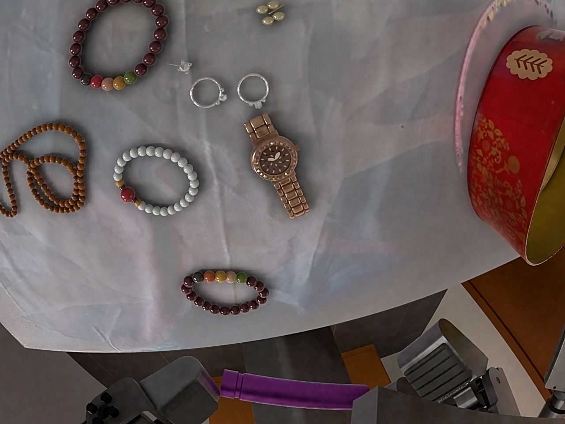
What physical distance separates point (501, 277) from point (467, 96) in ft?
5.617

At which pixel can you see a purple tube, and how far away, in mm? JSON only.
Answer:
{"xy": [333, 400], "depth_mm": 89}

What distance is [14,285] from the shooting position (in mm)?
195

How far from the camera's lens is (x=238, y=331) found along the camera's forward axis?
0.964ft

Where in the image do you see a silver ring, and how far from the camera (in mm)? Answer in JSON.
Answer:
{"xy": [223, 98], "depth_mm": 157}

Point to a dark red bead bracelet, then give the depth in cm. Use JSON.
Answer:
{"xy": [74, 63], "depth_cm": 11.7}

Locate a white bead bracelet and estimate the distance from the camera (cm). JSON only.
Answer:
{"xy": [128, 192], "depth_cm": 17.1}

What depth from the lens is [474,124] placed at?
0.679ft

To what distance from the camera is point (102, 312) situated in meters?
0.239

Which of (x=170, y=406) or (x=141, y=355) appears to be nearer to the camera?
(x=170, y=406)

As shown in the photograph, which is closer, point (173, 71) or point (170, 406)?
point (170, 406)

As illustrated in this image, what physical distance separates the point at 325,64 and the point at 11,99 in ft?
0.748

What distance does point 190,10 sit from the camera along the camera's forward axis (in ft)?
0.415

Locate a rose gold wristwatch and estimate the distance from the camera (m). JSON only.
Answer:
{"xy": [279, 162], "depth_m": 0.182}

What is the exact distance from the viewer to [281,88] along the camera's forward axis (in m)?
0.166

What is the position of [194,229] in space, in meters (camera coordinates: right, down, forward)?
(-0.069, 0.014, 0.209)

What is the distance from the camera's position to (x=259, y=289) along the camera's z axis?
0.808 feet

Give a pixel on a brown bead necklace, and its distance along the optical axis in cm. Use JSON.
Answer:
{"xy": [77, 179], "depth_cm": 15.9}

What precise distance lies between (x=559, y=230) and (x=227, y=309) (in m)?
0.458

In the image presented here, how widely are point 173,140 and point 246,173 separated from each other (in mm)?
57

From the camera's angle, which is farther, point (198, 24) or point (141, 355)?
point (141, 355)

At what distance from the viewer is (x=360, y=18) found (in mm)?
147

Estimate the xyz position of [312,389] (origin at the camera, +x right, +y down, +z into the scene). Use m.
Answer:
(0.012, 0.069, 0.091)
